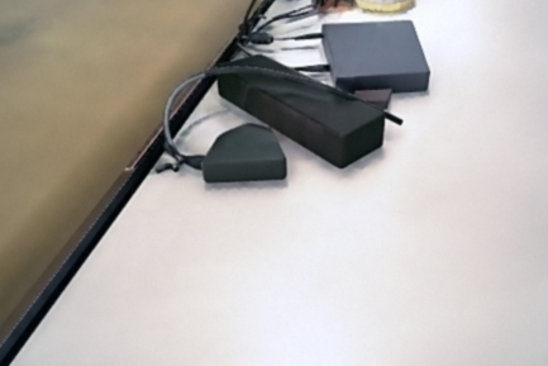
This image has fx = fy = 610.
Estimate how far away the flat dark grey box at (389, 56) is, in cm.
76.4
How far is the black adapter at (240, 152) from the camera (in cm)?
62.6
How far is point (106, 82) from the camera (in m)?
0.771
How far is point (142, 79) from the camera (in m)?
0.775
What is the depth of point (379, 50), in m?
0.777
